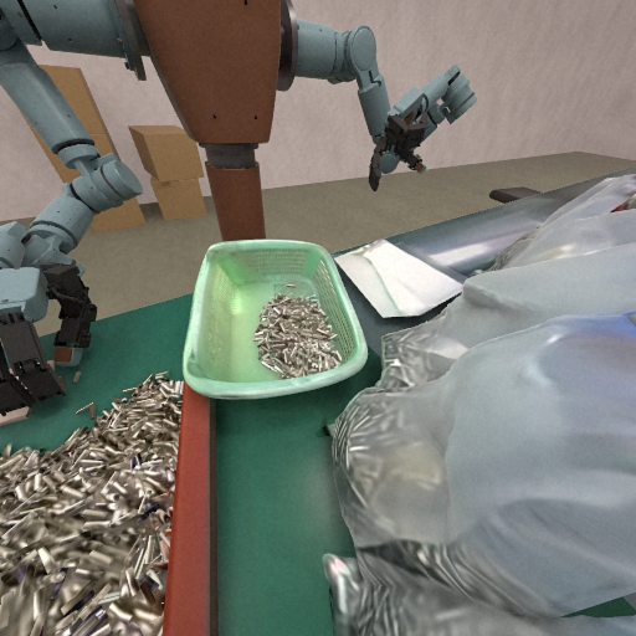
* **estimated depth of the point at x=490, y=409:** 13.3 centimetres
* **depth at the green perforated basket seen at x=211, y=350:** 30.7 centimetres
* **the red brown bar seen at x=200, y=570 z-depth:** 18.2 centimetres
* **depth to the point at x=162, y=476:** 23.6 centimetres
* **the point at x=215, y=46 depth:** 48.9 centimetres
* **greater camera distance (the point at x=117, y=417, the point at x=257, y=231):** The point at x=257, y=231
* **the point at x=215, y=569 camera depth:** 19.5 centimetres
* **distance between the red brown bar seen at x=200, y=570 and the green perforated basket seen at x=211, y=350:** 20.2 centimetres
